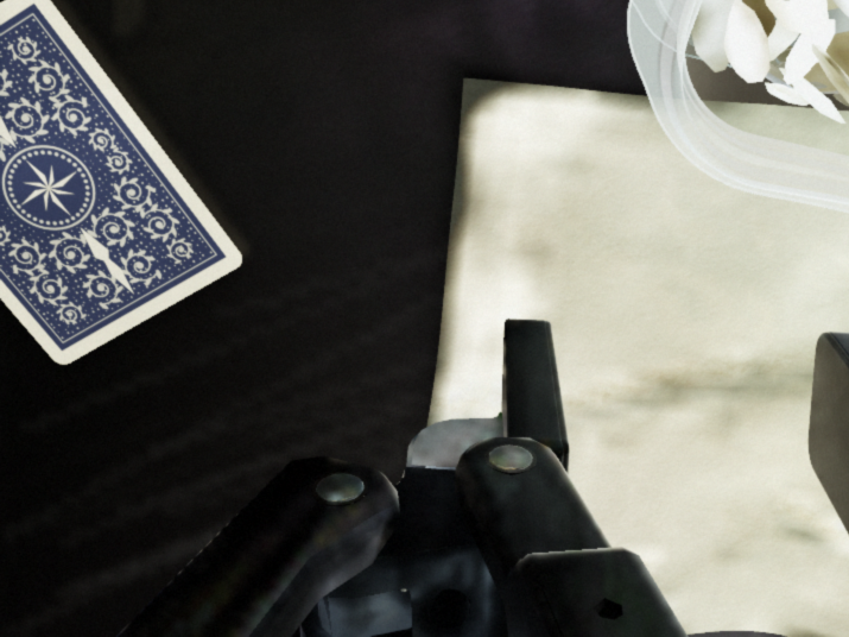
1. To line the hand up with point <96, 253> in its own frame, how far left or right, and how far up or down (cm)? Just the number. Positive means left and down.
(+13.2, +2.8)
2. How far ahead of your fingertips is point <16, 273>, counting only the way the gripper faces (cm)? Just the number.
11.5
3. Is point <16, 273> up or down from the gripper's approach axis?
down
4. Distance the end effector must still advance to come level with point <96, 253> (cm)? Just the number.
11.6
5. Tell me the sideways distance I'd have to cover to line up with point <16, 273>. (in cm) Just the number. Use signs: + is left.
+15.4
